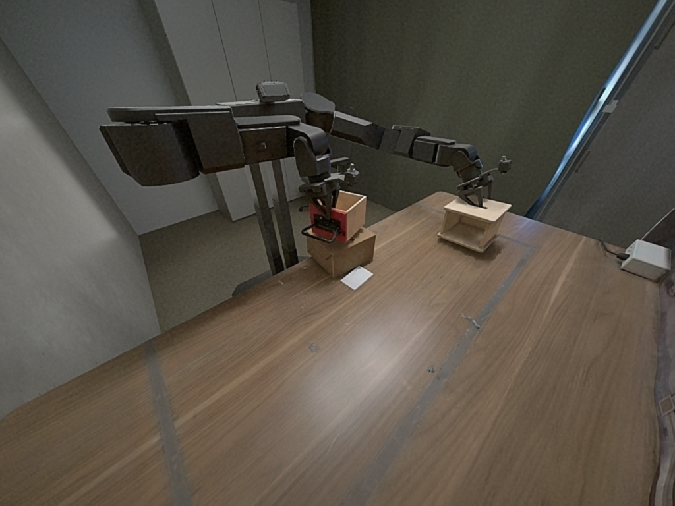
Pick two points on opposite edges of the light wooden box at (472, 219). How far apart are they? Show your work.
Actual size ~ 19.8 cm
Endpoints: (443, 209), (498, 229)
Apparent size = sqrt((498 - 443)**2 + (229 - 209)**2) = 59 px
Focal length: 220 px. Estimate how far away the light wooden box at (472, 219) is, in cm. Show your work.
Depth = focal length * actual size / apparent size = 220 * 19.8 / 59 = 73.8 cm
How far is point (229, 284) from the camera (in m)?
1.830
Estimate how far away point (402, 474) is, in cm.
32.1
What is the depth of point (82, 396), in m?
0.408
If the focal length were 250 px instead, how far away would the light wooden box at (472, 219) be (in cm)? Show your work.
Depth = focal length * actual size / apparent size = 250 * 19.8 / 59 = 83.9 cm
